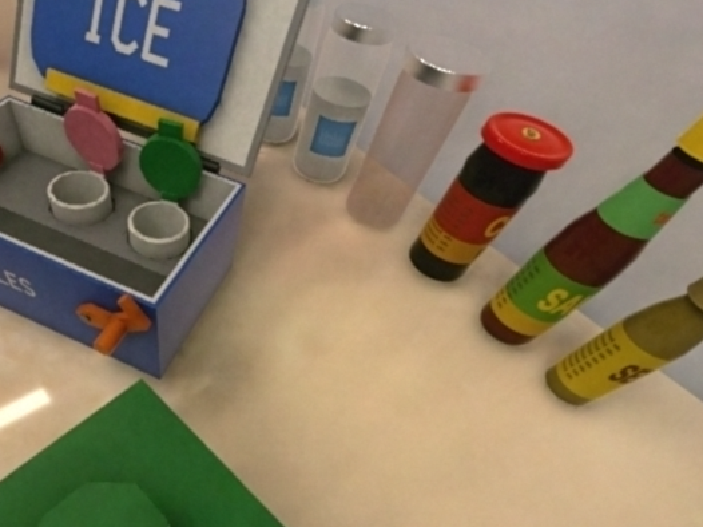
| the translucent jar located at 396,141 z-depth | 42.6 centimeters |
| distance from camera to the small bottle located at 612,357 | 36.3 centimeters |
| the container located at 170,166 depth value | 30.3 centimeters |
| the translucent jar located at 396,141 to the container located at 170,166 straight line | 20.8 centimeters |
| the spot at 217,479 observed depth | 12.4 centimeters |
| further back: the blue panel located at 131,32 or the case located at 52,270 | the blue panel |
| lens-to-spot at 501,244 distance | 55.7 centimeters |
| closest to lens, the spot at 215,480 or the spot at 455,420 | the spot at 215,480 |
